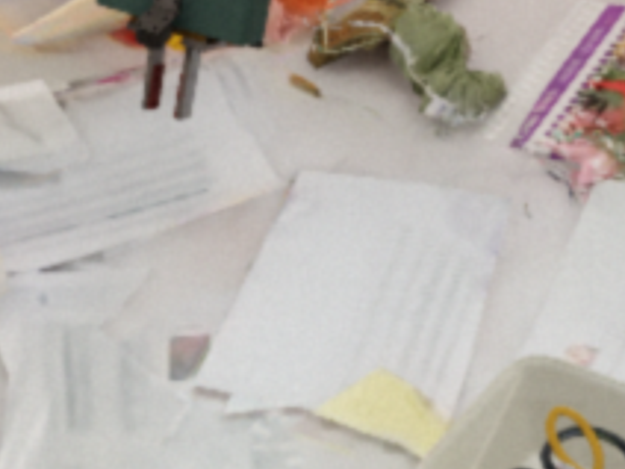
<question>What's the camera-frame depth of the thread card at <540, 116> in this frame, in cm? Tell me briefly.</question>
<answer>Maybe 200 cm.</answer>
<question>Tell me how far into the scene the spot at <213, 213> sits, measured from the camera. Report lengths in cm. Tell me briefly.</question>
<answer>Depth: 194 cm.</answer>
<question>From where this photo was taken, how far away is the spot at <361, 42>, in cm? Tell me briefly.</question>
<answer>Around 204 cm.</answer>
